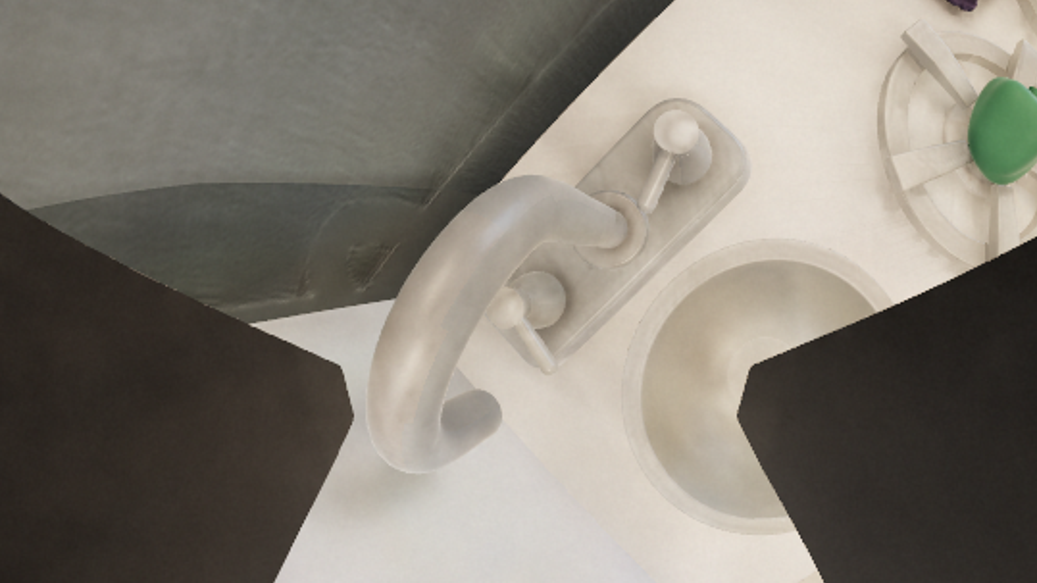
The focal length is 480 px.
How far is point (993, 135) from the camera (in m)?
0.127
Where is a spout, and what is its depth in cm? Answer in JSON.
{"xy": [449, 426], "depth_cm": 13.9}
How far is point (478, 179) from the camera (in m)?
0.372
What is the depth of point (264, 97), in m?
0.149
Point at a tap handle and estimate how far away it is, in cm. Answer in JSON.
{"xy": [524, 304], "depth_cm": 19.7}
